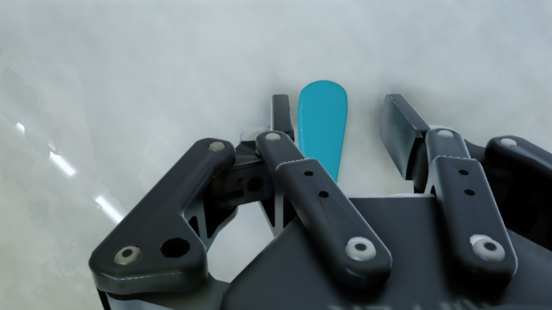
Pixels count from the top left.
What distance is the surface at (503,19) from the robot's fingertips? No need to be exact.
9cm
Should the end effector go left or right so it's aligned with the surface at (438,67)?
Right
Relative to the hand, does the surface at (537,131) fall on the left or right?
Right
